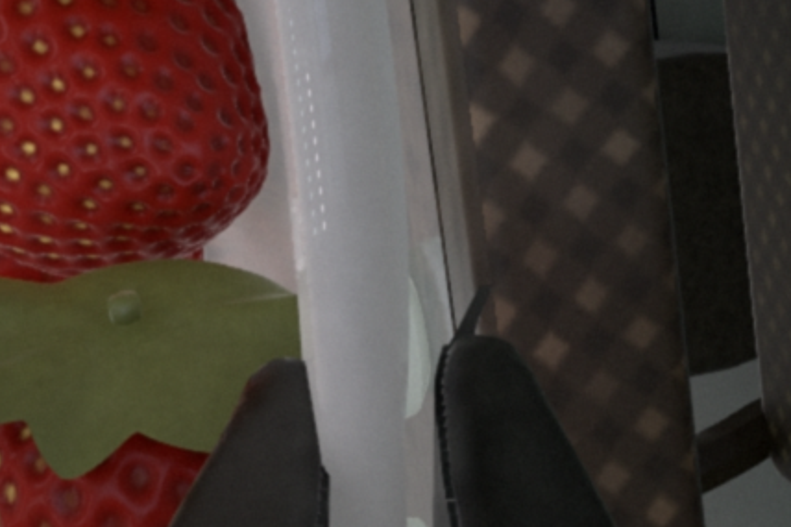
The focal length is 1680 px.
hmm, the strawberry at 24,108... left of my hand or right? -> Left.
Forward gap along the approach axis between gripper tips and the strawberry at 24,108? -> Approx. 1.6 inches.
